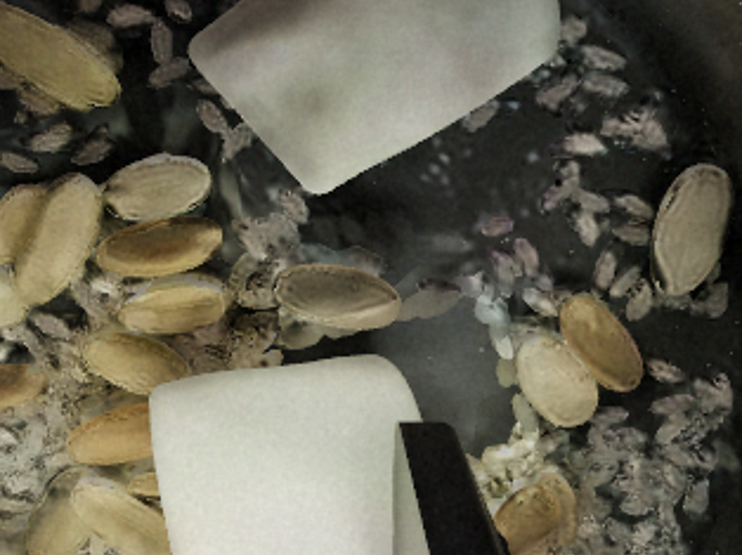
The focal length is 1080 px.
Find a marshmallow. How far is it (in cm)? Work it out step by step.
Location: (239, 449)
Opposite edges: (163, 509), (392, 481)
Size in pixels = √((392 − 163)² + (509 − 481)²) = 231 px
Physical size ≈ 2.6 cm
Depth = focal length × physical size / size in pixels = 1080 × 2.6 / 231 = 12.2 cm
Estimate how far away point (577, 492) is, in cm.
15.2
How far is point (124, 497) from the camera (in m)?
0.14
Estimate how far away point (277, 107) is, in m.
0.11
